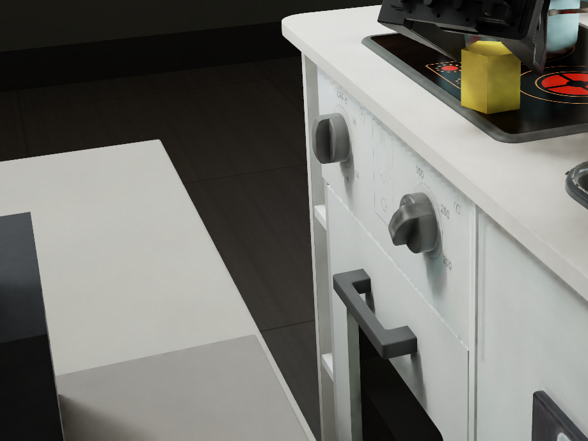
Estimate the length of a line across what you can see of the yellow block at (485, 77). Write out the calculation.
Physical span ≈ 4.0 cm
Endpoints: (461, 77), (520, 77)
Span in the image = 520 − 461 = 59 px
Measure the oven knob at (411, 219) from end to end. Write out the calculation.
Physical span ≈ 4.0 cm
Endpoints: (407, 193), (417, 253)
Span in the image = √((417 − 407)² + (253 − 193)²) = 61 px
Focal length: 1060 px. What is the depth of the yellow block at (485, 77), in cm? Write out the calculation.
Distance = focal length × physical span / span in the image = 1060 × 4.0 / 59 = 71.9 cm
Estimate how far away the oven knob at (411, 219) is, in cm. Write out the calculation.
Distance = focal length × physical span / span in the image = 1060 × 4.0 / 61 = 69.5 cm
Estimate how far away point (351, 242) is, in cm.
89.5
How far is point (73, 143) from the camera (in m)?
2.27
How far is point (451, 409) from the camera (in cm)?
72.5
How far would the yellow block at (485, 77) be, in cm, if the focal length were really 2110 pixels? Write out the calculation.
Distance = focal length × physical span / span in the image = 2110 × 4.0 / 59 = 143.1 cm
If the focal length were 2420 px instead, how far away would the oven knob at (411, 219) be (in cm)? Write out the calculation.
Distance = focal length × physical span / span in the image = 2420 × 4.0 / 61 = 158.7 cm
